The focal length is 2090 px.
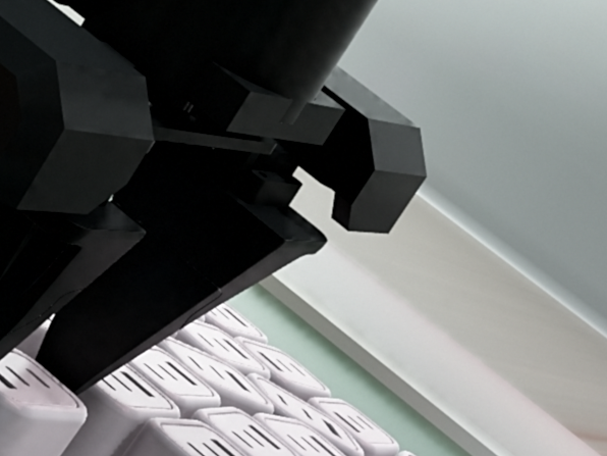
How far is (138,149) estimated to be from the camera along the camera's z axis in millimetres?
413

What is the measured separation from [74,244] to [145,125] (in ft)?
0.095

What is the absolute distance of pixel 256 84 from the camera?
17.76 inches

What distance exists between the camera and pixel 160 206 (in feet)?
1.685

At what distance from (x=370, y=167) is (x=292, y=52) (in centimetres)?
7.0

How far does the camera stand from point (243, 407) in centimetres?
63.7

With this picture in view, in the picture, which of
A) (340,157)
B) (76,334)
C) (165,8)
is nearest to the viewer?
(165,8)

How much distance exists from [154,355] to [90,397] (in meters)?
0.077

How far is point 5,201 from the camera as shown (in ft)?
1.277

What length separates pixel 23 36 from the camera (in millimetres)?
390

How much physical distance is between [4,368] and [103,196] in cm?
9.3

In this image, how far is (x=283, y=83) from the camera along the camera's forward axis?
1.492ft

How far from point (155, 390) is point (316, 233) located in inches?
3.08

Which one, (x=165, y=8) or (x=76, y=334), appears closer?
(x=165, y=8)

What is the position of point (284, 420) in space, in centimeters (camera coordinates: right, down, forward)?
(-0.6, 5.9, 64.4)

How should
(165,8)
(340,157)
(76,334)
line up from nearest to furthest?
(165,8)
(76,334)
(340,157)

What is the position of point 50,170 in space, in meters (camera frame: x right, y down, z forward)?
(-0.048, -0.011, 0.392)

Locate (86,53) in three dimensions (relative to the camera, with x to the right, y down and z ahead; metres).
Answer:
(-0.042, -0.034, 0.406)

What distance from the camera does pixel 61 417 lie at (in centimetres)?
49.1

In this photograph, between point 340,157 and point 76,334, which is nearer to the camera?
point 76,334

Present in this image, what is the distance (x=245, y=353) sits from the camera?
2.298ft

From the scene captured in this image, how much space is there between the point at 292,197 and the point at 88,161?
13.3cm
